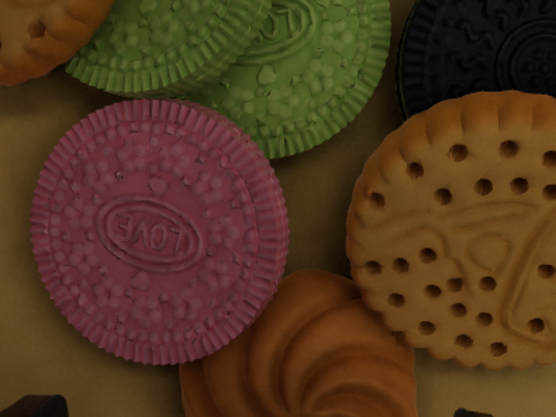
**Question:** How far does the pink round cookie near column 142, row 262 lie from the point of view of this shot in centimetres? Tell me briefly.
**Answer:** 17.2 cm or so.

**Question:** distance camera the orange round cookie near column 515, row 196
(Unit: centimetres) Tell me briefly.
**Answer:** That's 15.6 cm.

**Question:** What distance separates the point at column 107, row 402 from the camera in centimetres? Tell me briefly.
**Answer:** About 18.6 cm from the camera.

